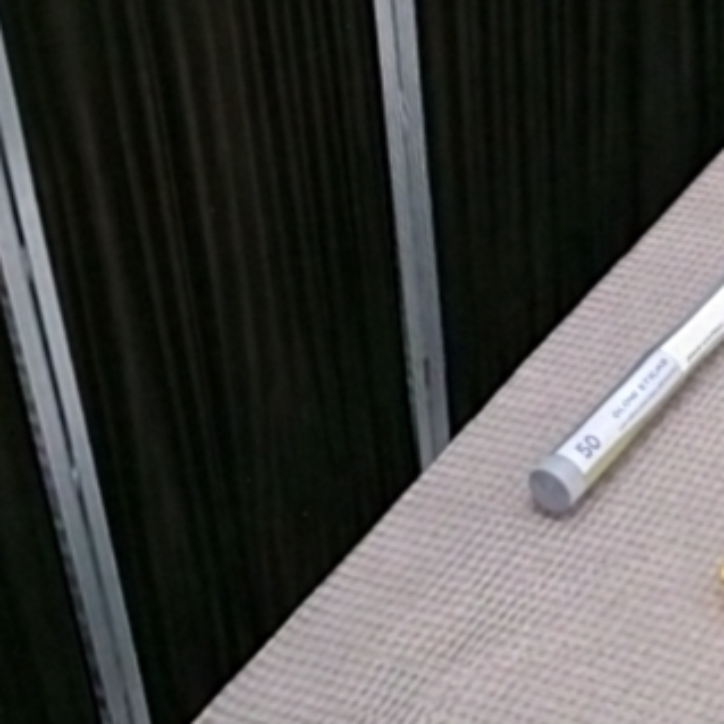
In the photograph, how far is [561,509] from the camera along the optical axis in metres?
1.608

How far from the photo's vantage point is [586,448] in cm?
161.5

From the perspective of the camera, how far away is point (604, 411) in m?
1.640

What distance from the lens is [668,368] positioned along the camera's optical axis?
1.676 m

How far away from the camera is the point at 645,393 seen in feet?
5.438

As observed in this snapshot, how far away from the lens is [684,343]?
1.694 m

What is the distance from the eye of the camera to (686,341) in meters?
1.696

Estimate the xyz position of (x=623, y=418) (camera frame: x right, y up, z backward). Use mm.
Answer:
(187, -41, -1639)

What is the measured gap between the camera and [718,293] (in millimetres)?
1733
